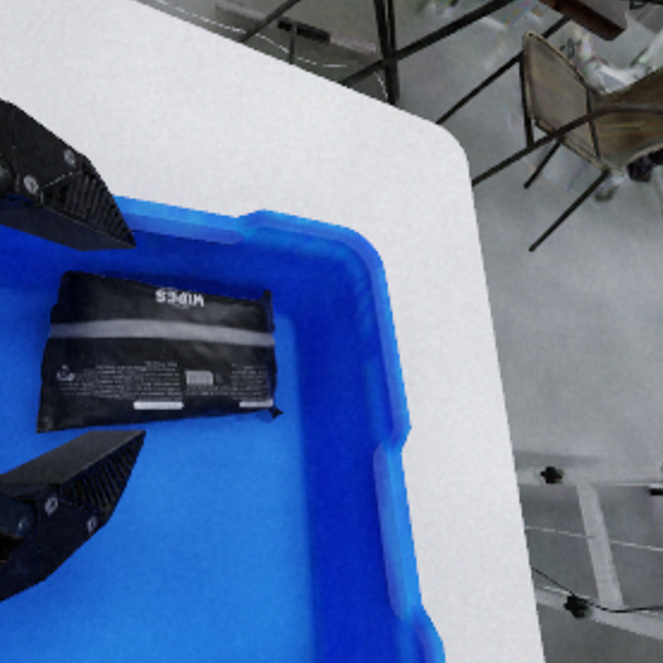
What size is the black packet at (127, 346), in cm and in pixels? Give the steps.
Real size ≈ 12.4 cm
Opposite edges: (43, 352), (272, 338)
Apparent size = √((272 - 43)² + (352 - 338)²) = 229 px
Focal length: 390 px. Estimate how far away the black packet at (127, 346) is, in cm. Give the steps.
Distance = focal length × real size / apparent size = 390 × 12.4 / 229 = 21.1 cm
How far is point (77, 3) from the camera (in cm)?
29.9
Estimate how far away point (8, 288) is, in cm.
21.8
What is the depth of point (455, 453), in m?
0.298
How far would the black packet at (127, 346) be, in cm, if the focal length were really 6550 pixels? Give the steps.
Distance = focal length × real size / apparent size = 6550 × 12.4 / 229 = 354.7 cm
